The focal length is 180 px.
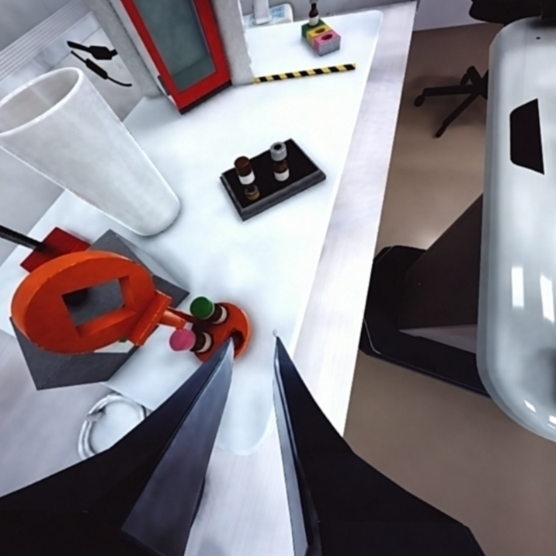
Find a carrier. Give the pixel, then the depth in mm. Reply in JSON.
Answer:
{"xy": [42, 314], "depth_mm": 52}

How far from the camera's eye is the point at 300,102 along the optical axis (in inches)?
11.71

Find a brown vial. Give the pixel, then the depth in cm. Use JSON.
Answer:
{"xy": [246, 178], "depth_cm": 19.6}

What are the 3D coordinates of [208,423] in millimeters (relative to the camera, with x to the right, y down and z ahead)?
(-29, 61, 74)

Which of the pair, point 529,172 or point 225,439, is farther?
point 529,172

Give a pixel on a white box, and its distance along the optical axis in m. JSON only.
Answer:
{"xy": [192, 46], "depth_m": 0.289}

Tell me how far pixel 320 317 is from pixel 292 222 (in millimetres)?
116

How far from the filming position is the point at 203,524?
0.531ft

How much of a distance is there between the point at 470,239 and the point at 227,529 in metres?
0.694

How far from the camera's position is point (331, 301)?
226 mm

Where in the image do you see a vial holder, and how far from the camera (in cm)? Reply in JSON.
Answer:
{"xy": [318, 40], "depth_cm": 33.3}

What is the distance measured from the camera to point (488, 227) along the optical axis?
9.06 inches

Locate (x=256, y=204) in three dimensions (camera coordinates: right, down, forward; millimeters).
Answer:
(-25, -83, 214)

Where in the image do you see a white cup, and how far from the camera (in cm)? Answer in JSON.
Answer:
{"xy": [81, 155], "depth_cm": 14.5}

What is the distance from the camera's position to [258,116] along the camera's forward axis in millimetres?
301

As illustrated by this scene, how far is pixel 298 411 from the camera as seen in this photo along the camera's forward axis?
0.199 ft

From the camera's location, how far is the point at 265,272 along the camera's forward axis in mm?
190

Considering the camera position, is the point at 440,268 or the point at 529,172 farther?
the point at 440,268

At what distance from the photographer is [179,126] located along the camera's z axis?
0.329m

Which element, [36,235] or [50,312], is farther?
[36,235]

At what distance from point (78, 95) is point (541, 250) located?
16.91 inches

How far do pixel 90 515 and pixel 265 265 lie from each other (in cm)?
17.3
